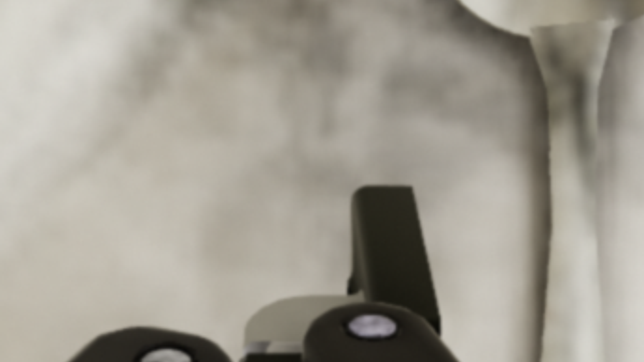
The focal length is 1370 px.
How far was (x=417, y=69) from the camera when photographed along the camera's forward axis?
0.191 metres

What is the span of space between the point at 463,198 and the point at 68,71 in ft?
0.193

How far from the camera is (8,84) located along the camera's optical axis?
186mm

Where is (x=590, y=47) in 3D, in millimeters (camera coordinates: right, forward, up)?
(36, 183, 18)

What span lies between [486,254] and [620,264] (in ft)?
0.066

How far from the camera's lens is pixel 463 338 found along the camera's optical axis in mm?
206

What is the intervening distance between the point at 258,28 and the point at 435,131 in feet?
0.095

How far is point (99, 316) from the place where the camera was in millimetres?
204

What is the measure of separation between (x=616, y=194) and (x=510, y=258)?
1.8 cm

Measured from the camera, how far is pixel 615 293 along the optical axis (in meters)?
0.204

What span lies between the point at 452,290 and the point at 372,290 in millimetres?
66

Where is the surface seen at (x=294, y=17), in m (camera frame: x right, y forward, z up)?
(-0.004, 0.188, 0.022)

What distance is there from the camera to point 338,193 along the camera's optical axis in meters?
0.197

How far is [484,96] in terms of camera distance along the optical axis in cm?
19.3

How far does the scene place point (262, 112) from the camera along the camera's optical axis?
0.193 m

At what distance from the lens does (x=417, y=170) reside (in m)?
0.196

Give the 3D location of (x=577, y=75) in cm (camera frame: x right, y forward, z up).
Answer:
(3.4, 18.4, 1.4)
